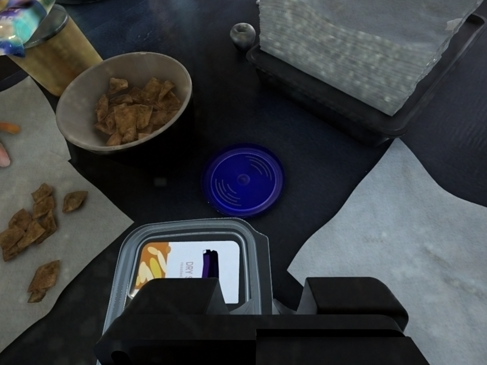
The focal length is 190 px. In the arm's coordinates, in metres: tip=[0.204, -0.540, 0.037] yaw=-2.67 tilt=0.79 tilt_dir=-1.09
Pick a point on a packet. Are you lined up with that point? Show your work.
Packet: at (32, 0)
Where the gripper would land if it went straight down: (262, 302)
Gap right in the image ≈ -0.240 m
Gap up in the image ≈ 0.299 m
Image right, in the arm's axes = (cos(yaw), sin(yaw)) = (cos(-2.67), sin(-2.67)) = (-0.891, -0.454)
Image up, in the arm's axes = (-sin(yaw), cos(yaw)) = (0.454, -0.891)
Move = gap right × image right + gap up × image up = -0.240 × (-0.891, -0.454) + 0.299 × (0.454, -0.891) = (0.350, -0.157) m
Target = tip + move = (0.204, -0.540) + (0.350, -0.157) = (0.554, -0.697) m
Length of the move = √(0.350² + (-0.157)²) = 0.384 m
Lined up (within 0.02 m)? 0.384 ≥ 0.02, so no
